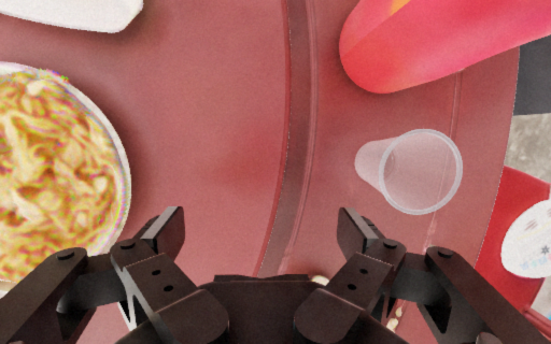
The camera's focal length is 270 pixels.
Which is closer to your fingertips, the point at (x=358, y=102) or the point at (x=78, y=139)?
point at (x=78, y=139)
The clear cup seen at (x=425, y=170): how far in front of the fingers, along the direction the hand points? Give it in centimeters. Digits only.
9.0
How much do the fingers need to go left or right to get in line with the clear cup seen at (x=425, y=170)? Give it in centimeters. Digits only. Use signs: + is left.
-15.0
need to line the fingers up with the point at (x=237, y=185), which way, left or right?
left
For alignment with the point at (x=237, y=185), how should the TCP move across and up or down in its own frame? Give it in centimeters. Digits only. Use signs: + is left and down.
(2.4, 1.1)
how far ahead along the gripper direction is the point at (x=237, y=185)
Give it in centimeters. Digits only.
9.6
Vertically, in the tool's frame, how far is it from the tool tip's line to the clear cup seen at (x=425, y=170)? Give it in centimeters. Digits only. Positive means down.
-0.3
